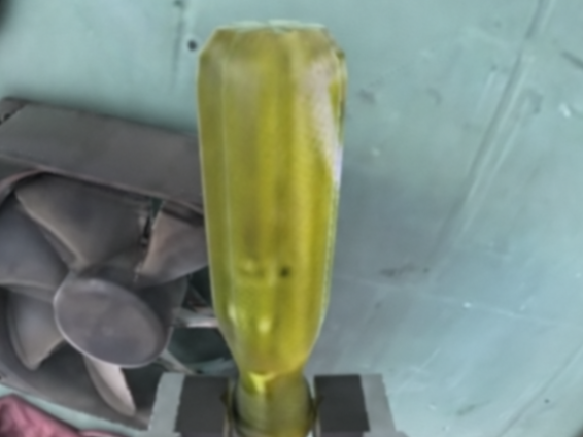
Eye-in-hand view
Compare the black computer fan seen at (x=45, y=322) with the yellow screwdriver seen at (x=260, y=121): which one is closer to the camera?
yellow screwdriver
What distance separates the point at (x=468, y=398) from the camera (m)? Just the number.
0.217
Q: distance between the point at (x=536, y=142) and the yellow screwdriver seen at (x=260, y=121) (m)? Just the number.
0.126
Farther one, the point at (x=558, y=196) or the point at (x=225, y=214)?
point at (x=558, y=196)
